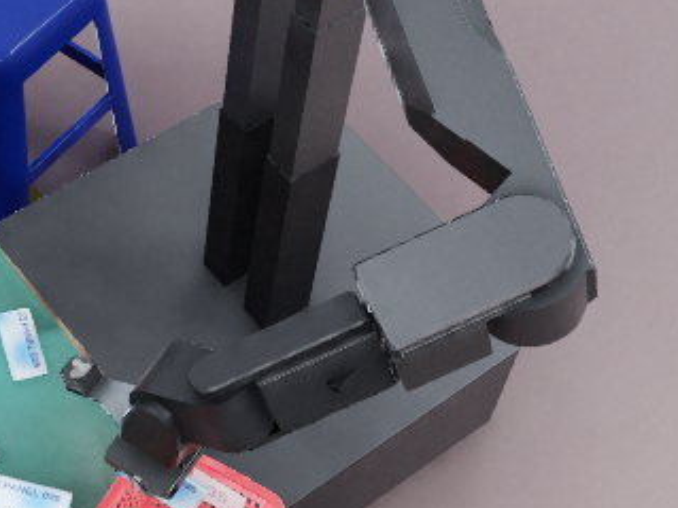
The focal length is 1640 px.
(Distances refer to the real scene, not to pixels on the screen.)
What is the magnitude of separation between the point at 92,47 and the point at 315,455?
40.00 inches

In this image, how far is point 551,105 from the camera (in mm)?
2944

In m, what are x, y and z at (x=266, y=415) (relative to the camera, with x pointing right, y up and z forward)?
(-0.058, -0.129, 1.311)

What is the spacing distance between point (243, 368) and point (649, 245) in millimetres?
1627

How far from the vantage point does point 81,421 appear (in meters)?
1.632

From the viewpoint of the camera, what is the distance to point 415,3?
4.529 ft

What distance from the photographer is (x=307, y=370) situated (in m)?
1.279

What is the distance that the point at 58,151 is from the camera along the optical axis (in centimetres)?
253.5

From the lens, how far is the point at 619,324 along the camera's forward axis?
269.0cm

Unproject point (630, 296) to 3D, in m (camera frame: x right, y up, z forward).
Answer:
(0.476, -0.070, 2.725)

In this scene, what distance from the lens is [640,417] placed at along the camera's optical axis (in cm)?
259.3

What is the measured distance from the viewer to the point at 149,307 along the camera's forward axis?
2307 mm

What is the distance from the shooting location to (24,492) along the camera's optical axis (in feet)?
4.986

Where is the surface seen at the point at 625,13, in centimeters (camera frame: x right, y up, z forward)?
(53.2, 44.7, 309.8)
